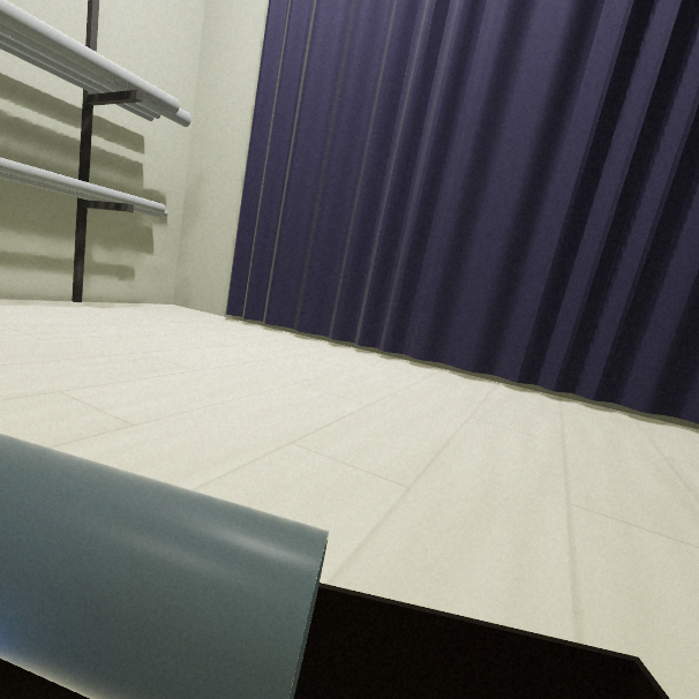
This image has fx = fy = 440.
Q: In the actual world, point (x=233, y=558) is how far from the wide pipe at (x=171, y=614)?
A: 1.8 cm
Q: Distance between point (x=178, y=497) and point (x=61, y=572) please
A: 3.4 cm
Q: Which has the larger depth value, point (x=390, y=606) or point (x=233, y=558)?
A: point (x=390, y=606)
